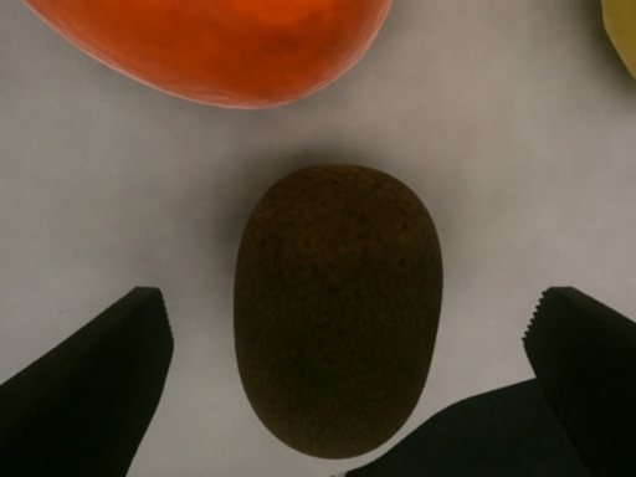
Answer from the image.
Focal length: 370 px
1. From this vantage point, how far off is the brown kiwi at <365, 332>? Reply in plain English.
The depth is 7.2 centimeters.
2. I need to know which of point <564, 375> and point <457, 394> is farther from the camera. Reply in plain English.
I'd go with point <457, 394>.
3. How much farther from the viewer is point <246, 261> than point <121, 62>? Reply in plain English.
2.1 centimeters farther.
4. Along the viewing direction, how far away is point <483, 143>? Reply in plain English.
Somewhere near 11.6 centimeters.
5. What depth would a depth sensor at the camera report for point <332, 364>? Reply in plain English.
Depth: 7.4 centimeters.
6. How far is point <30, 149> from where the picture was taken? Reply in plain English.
I'd estimate 10.2 centimeters.
